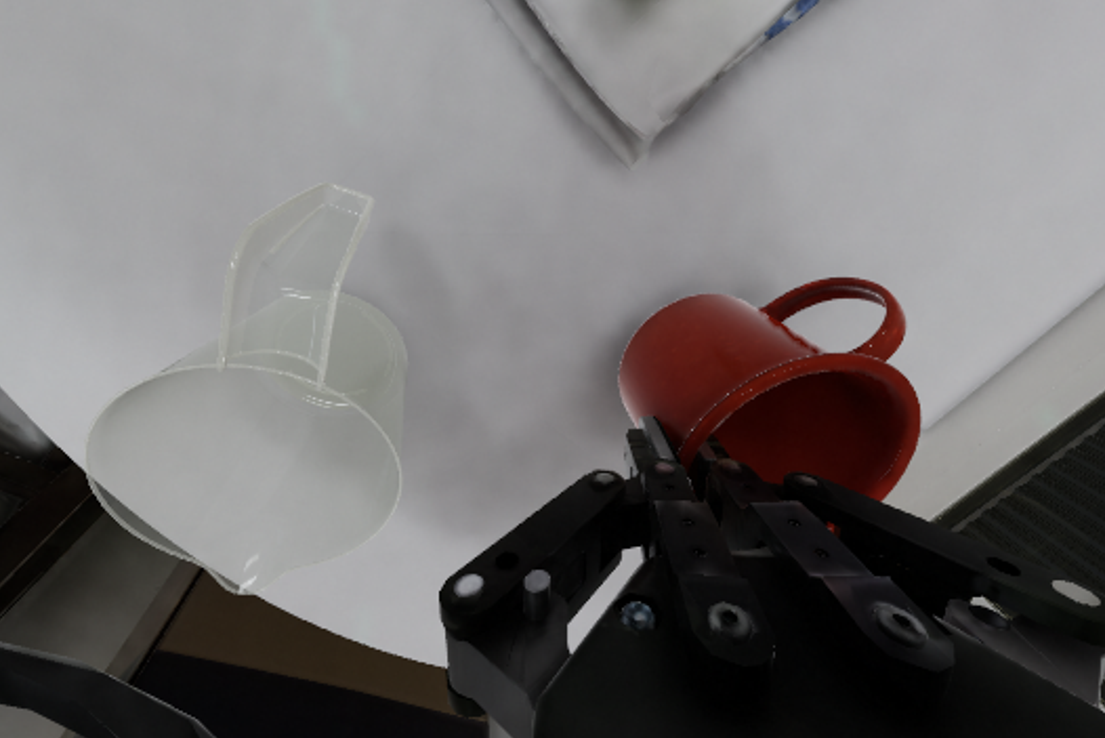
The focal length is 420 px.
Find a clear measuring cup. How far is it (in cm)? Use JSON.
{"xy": [225, 474], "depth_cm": 15.8}
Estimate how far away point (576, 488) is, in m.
0.110
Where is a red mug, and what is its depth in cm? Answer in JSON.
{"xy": [759, 402], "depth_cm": 21.3}
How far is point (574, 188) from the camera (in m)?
0.184
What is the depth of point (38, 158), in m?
0.146
